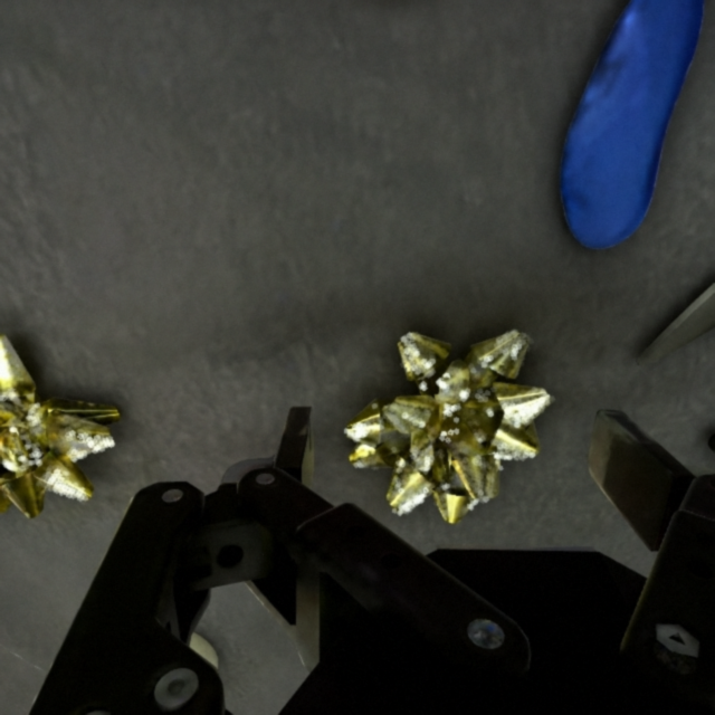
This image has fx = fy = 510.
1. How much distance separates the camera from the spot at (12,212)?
0.155 m
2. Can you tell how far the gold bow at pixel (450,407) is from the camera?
0.177 m
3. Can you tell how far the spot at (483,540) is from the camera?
0.215 m
